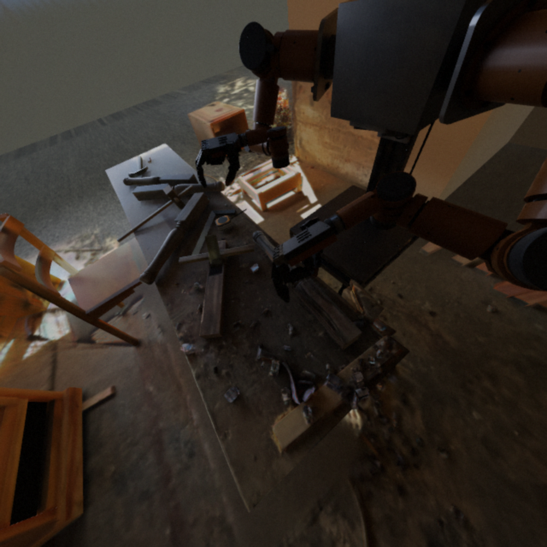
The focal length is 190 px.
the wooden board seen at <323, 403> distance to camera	449 mm
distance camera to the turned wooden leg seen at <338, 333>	486 mm
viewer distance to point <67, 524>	895 mm
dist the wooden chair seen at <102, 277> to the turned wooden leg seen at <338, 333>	1365 mm
